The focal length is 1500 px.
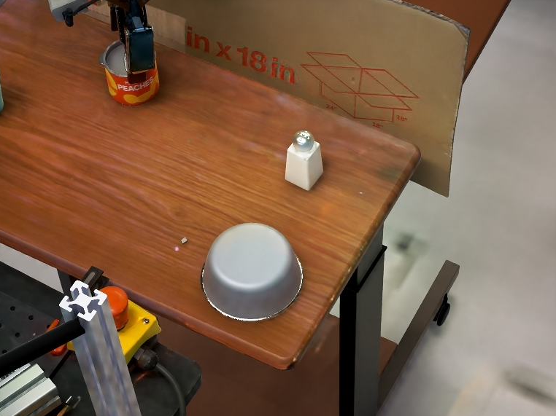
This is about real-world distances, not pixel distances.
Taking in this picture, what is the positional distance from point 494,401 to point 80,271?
0.974 m

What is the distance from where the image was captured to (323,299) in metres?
1.703

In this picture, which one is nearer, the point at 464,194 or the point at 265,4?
the point at 265,4

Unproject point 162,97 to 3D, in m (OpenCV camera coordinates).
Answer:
(-0.146, -0.140, 1.885)

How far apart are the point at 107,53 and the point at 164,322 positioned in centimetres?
74.7

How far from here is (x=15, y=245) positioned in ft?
5.796

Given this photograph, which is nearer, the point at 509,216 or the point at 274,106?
the point at 274,106

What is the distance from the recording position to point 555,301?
2584mm

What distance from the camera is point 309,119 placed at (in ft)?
6.093

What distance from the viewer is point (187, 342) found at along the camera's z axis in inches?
97.43

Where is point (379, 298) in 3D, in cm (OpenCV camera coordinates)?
(14.2, 12.6, 208.9)

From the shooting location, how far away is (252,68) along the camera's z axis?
6.323 feet

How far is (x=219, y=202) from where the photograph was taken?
1.787 m

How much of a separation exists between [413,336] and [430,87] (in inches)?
29.91

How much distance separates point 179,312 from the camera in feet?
5.575

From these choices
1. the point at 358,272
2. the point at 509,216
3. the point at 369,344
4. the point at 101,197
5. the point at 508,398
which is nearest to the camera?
the point at 101,197

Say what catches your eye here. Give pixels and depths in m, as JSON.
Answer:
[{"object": "metallic grey bowl", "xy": [250, 286], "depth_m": 1.658}, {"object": "white salt shaker", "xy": [296, 171], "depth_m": 1.776}]

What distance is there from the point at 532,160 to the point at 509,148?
0.158ft
